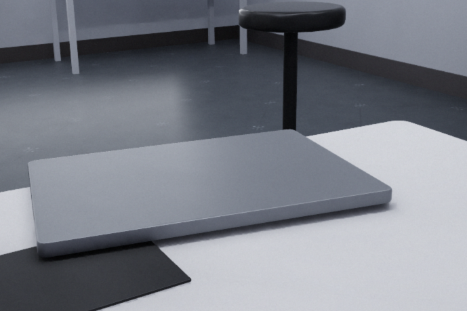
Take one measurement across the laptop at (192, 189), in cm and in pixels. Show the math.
True size ≈ 36.7 cm
Opposite edges: (32, 209), (360, 169)
Size in pixels = √((360 − 32)² + (209 − 169)²) = 330 px
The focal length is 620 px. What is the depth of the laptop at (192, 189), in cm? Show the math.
Distance from the camera = focal length × true size / size in pixels = 620 × 36.7 / 330 = 69.0 cm
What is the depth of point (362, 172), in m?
0.700
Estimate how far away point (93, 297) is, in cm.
50.5
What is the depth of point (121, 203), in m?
0.643
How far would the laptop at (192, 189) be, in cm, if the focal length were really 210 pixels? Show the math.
Distance from the camera = focal length × true size / size in pixels = 210 × 36.7 / 330 = 23.4 cm
